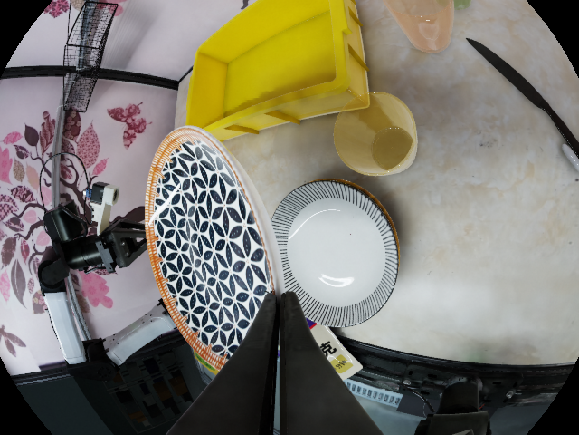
**Can you tell how far point (x=249, y=358) is from the camera in millimeters?**
54

**Now find how far the translucent yellow cup seen at (x=380, y=120) is from point (x=475, y=263). (in millimeters)**
211

**By what amount is point (x=111, y=162) deeper than point (x=168, y=267) in millimeters?**
356

